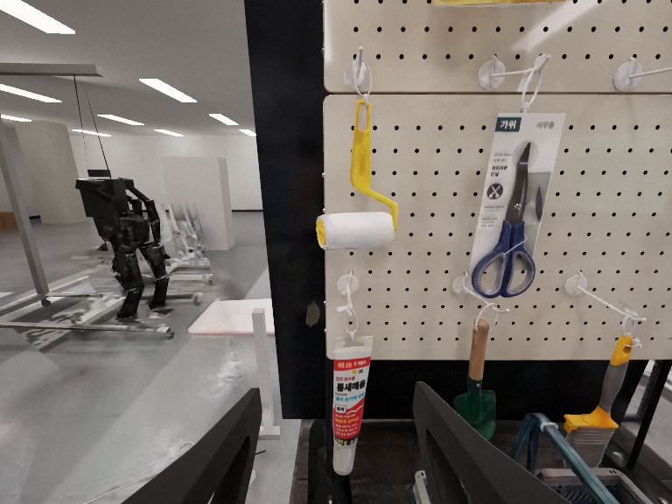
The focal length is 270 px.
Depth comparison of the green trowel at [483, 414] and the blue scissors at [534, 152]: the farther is the green trowel.
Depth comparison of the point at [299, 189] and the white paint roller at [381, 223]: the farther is the point at [299, 189].
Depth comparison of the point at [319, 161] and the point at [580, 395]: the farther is the point at [580, 395].
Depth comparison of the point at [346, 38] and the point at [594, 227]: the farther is the point at [594, 227].
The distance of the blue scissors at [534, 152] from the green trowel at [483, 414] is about 361 millimetres.
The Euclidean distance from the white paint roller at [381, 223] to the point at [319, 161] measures 197 millimetres.
